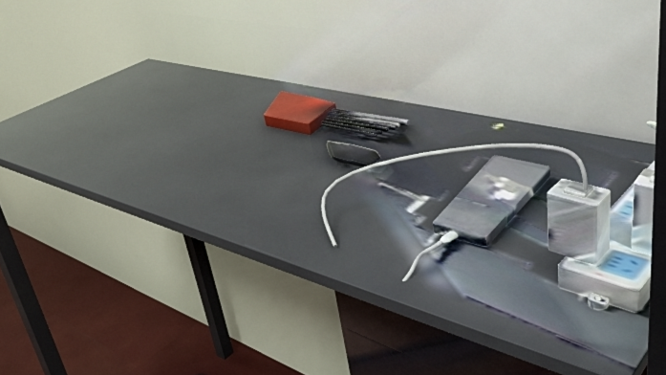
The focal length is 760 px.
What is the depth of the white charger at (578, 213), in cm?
70.1
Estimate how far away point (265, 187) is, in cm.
97.4
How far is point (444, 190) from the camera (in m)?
0.900
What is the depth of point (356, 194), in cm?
92.3
